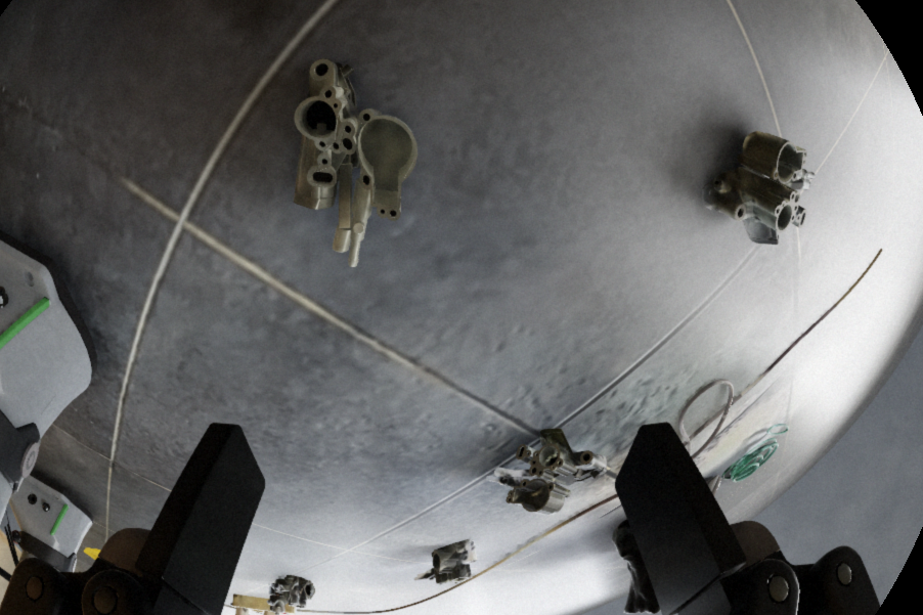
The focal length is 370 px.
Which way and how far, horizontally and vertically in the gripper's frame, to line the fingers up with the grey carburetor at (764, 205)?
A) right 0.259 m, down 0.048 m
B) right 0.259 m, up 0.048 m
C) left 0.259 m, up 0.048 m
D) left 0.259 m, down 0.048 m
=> B)
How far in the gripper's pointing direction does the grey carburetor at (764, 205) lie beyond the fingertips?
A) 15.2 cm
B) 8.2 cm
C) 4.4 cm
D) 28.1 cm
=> A)
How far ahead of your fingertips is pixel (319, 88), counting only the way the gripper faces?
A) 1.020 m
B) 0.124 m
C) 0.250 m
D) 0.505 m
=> B)
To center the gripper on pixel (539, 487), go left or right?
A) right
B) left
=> A)
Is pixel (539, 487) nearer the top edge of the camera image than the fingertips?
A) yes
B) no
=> B)
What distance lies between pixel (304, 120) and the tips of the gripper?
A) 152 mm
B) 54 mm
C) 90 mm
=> A)
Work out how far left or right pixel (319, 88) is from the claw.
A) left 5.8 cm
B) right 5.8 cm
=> A)
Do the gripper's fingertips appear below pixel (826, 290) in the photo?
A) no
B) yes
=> B)
